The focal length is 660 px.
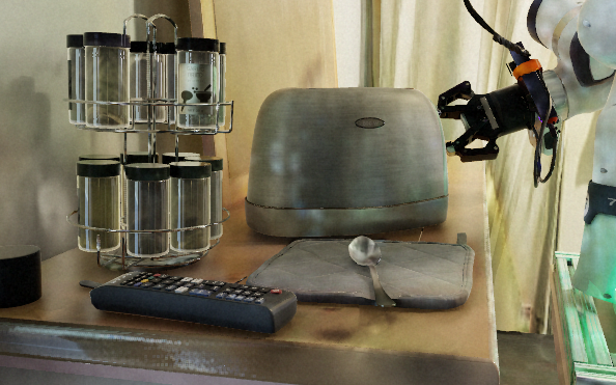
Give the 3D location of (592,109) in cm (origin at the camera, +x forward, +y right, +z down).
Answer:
(105.6, 45.9, -13.4)

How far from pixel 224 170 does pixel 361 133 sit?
0.292 meters

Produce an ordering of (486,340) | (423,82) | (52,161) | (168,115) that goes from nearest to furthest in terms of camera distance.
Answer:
(486,340) → (168,115) → (52,161) → (423,82)

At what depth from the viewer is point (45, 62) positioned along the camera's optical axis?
0.766 meters

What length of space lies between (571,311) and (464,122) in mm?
372

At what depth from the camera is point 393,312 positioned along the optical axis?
56.1 centimetres

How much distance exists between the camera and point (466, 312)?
55.9cm

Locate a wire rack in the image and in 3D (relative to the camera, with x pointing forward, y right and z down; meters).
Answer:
(183,259), at (0.713, -0.135, 0.073)

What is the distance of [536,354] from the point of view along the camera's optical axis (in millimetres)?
2658

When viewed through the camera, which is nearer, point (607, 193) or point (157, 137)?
point (607, 193)

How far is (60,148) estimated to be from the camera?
80.2 cm

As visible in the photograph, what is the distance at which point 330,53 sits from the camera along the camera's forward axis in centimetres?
176.2

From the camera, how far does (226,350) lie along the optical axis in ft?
1.672

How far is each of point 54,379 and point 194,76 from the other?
324 millimetres

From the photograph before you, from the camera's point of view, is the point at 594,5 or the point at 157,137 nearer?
the point at 594,5

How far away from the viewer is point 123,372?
0.577 m

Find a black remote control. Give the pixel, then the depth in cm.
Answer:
[236, 297], 52.5 cm

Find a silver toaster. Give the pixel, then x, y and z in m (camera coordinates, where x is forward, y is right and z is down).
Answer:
(294,168), at (0.802, -0.017, -0.029)

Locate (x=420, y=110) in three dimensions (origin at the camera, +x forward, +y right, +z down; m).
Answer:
(0.851, 0.146, -0.106)

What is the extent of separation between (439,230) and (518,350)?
2.050 m
